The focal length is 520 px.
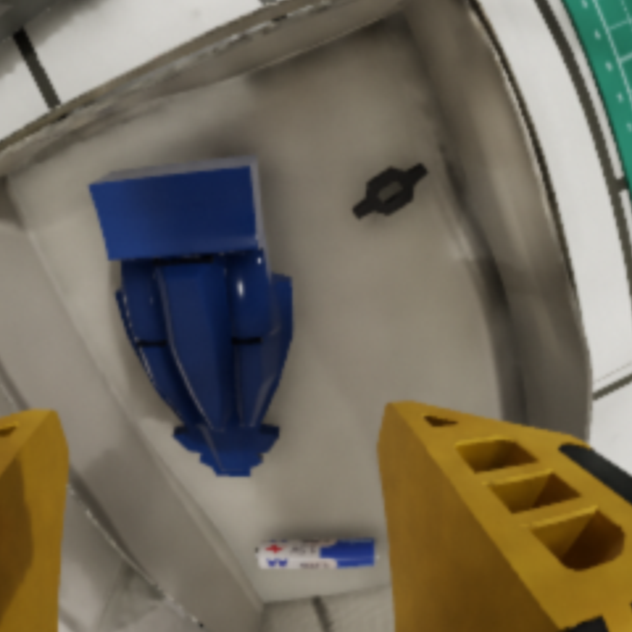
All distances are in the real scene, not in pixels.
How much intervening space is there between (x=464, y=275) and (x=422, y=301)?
1.5 centimetres

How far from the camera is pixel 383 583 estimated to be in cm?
22.5

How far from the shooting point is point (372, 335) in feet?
0.540

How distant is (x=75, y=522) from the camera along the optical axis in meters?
0.235

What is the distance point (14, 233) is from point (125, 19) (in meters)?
0.075

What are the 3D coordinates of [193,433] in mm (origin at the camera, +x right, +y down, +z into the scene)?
(-42, 42, 176)

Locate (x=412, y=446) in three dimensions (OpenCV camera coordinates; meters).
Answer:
(0.016, 0.021, 0.082)

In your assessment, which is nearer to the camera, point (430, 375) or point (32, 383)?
point (32, 383)

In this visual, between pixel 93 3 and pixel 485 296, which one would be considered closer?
pixel 93 3

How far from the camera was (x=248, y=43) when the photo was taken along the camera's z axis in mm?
94

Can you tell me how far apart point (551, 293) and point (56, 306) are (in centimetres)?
15.0

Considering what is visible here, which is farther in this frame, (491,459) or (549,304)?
(549,304)

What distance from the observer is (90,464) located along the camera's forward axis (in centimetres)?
15.7

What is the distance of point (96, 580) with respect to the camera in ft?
0.760

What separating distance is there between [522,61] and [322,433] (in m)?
0.138

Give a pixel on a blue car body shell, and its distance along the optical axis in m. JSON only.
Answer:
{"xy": [219, 385], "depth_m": 0.153}

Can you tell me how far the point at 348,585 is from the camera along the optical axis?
0.740 ft

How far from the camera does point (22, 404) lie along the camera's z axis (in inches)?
5.31
